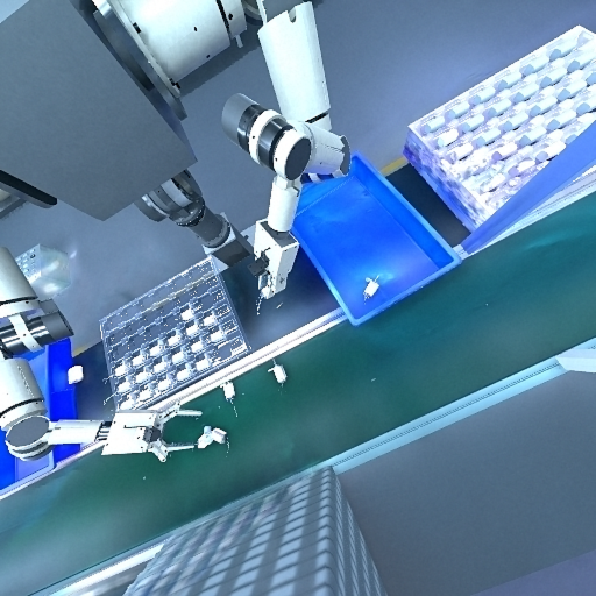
the slotted plastic tray located at (139, 318) distance from lens (millimetres): 752
the belt rail located at (207, 387) distance from lens (millimetres): 657
the blue bin located at (366, 207) distance from lens (millimetres): 673
point (210, 411) distance from lens (millimetres): 647
point (491, 361) distance from lens (millimetres): 521
point (448, 165) distance from lens (millimetres): 559
camera-to-point (560, 48) distance (millimetres): 552
